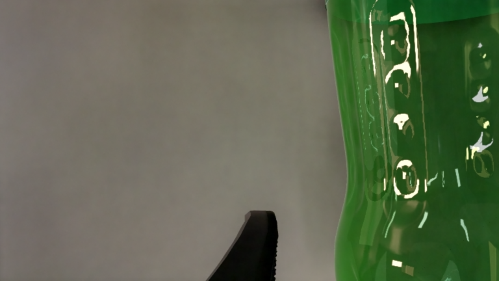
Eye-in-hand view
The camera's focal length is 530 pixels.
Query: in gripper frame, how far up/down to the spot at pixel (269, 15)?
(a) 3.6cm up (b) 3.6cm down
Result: (a) 3.6cm up
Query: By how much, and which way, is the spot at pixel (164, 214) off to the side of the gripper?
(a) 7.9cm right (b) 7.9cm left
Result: (b) 7.9cm left
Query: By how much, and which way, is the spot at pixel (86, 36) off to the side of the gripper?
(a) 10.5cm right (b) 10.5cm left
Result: (b) 10.5cm left
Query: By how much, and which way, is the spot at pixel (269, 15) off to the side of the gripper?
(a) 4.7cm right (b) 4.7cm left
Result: (b) 4.7cm left
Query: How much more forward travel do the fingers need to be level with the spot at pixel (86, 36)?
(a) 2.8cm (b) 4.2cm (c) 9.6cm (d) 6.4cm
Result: (d) 6.4cm
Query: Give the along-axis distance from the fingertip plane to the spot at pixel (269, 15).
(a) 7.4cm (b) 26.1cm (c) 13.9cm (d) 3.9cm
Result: (a) 7.4cm
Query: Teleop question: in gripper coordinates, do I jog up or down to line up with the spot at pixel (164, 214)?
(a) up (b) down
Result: (b) down
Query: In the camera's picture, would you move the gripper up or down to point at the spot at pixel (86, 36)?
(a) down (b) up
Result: (b) up
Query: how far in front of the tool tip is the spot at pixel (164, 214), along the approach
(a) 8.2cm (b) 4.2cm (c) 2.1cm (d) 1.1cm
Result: (b) 4.2cm
